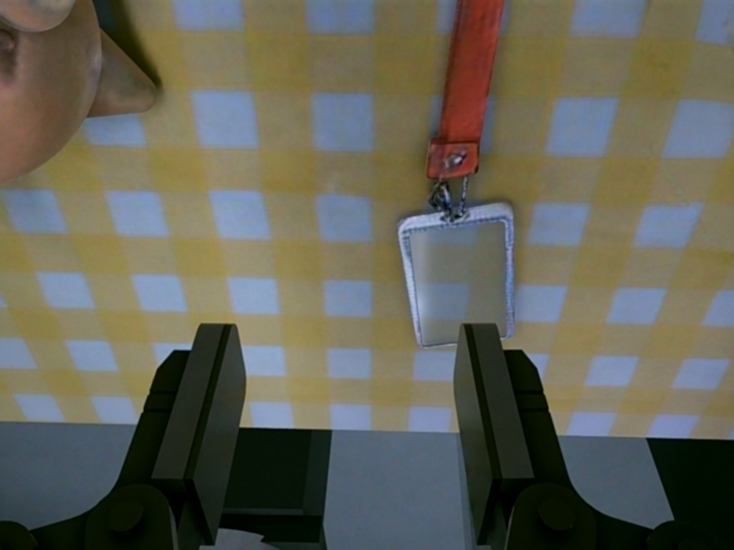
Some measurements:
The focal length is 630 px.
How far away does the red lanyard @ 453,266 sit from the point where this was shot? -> Roughly 33.6cm from the viewpoint.
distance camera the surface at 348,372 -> It's 39.8cm away.
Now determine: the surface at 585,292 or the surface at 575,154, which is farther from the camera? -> The surface at 585,292, I'd say.
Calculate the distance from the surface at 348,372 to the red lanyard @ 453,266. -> I get 10.8cm.
